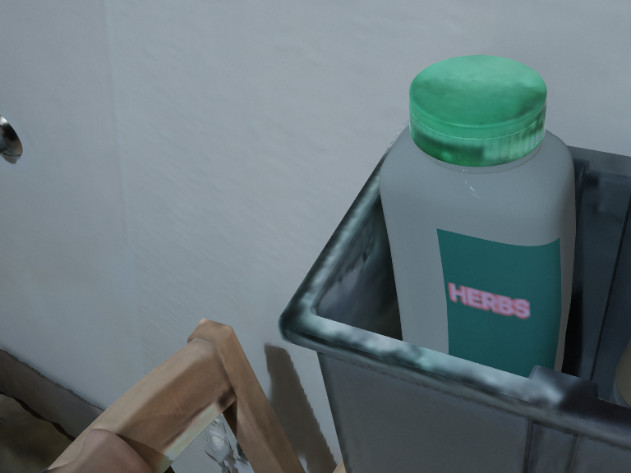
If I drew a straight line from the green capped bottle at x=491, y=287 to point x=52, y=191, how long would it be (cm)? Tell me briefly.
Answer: Approximately 69.2 cm.
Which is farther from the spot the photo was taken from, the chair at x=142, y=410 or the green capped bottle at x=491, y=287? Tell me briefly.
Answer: It would be the chair.
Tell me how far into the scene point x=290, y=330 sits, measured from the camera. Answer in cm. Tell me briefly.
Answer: I'd say 30.8 cm.
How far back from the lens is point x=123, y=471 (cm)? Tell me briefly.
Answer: Looks like 56.9 cm.
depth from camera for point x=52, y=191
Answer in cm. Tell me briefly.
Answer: Roughly 90.2 cm from the viewpoint.
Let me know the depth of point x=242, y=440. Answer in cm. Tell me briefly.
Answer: I'd say 73.7 cm.
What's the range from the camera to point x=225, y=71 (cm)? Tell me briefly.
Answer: It's roughly 57.9 cm from the lens.
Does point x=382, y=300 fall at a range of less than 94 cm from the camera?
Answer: yes
